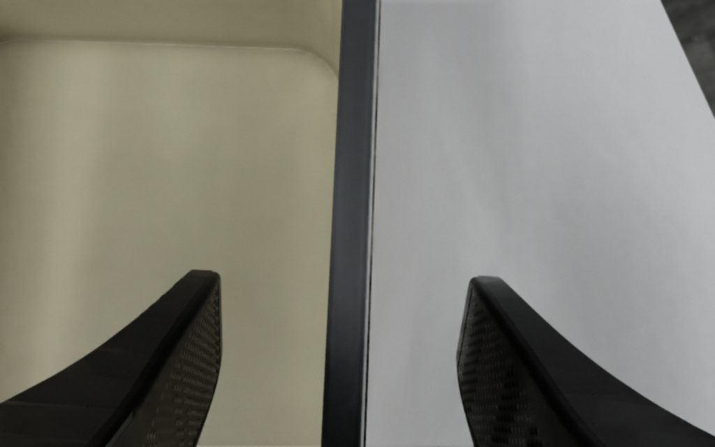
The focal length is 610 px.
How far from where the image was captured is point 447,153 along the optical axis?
338 millimetres

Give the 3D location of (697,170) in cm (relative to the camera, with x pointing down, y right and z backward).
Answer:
(-2.9, 18.5, -33.4)

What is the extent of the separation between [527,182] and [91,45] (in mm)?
256

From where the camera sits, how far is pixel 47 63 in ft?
1.136

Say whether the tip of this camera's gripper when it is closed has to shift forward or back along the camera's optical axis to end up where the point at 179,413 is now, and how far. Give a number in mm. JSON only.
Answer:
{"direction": "back", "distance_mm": 25}

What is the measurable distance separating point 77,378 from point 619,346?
0.297m

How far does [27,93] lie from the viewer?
34.3cm

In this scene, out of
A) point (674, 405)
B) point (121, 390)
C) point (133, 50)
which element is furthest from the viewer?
point (133, 50)

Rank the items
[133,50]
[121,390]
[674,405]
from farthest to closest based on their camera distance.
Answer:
[133,50]
[674,405]
[121,390]

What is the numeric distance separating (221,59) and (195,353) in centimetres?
27.1

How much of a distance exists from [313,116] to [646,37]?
0.195m

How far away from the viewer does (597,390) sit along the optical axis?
81 millimetres

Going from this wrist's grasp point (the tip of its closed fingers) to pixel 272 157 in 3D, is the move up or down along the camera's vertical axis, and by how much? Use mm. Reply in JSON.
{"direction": "up", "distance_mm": 54}

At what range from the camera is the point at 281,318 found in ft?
1.047

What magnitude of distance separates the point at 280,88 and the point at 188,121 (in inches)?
2.13

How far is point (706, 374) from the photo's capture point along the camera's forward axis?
1.033 ft

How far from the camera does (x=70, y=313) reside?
0.321m

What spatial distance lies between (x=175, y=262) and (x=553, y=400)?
0.275 meters

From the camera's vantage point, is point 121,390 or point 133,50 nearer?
point 121,390

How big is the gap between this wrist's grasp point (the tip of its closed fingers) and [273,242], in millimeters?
207

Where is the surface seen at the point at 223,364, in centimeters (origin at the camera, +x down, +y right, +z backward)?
(7.3, -6.9, -31.6)

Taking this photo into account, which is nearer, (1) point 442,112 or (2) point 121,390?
(2) point 121,390

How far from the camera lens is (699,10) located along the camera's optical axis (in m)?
1.152

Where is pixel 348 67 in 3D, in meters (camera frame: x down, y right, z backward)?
(-0.031, -0.002, -0.123)

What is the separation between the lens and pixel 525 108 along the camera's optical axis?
0.342 metres

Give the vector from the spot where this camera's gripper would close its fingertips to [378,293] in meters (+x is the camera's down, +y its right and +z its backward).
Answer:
(0.019, 0.014, -0.201)
